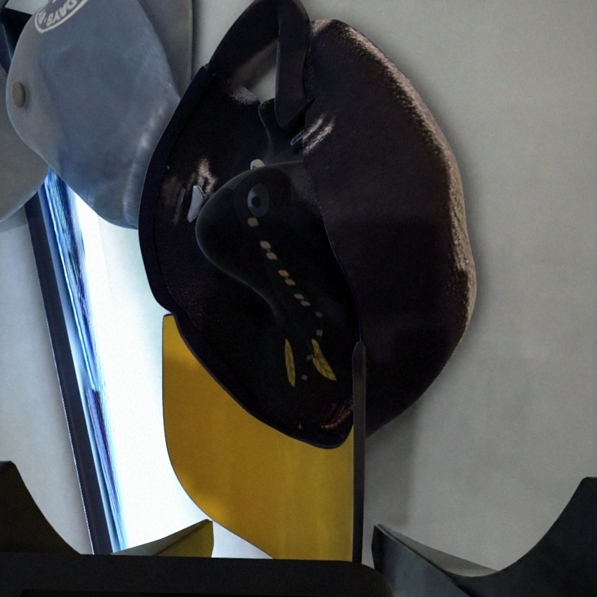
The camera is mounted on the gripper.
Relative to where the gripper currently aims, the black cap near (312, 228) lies 7 mm right and 91 mm up.
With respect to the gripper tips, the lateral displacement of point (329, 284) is 14 mm right.
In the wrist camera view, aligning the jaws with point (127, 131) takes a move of 95 mm left and 125 mm up.
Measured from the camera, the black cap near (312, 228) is 164 mm away.
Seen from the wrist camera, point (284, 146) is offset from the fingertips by 6 mm left.
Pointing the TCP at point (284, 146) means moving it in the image up.
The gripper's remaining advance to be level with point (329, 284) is 59 mm.
